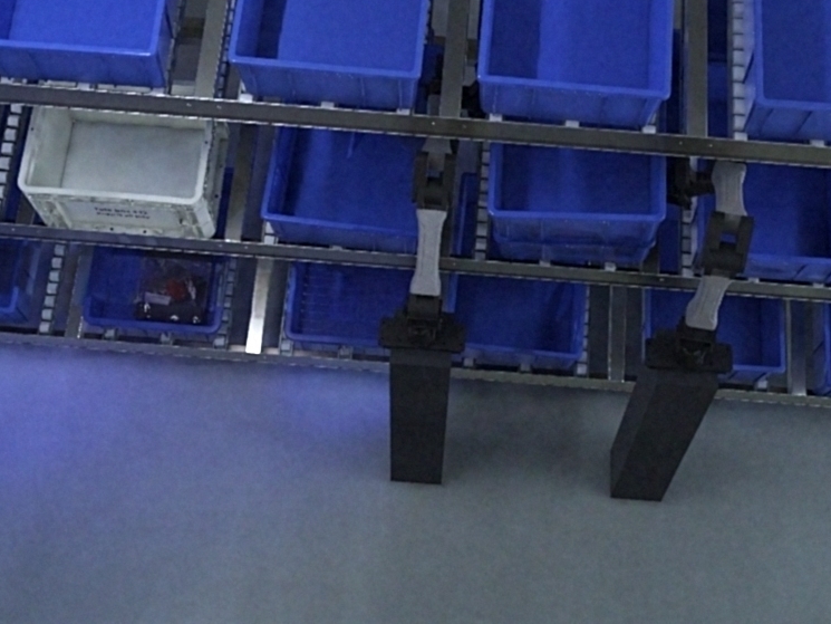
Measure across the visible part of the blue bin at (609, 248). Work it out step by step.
Physical size ≈ 34.5 cm
Edges: (498, 244), (648, 249)
Apparent size = √((648 - 498)² + (249 - 244)²) = 150 px
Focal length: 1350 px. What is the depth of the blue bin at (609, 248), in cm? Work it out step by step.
Distance from the camera = focal length · physical size / apparent size = 1350 · 34.5 / 150 = 310.5 cm
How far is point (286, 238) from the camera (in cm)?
319.4
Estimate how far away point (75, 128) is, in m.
3.296
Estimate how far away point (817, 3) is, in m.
2.824
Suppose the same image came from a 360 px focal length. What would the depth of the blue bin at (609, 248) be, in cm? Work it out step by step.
Distance from the camera = focal length · physical size / apparent size = 360 · 34.5 / 150 = 82.8 cm
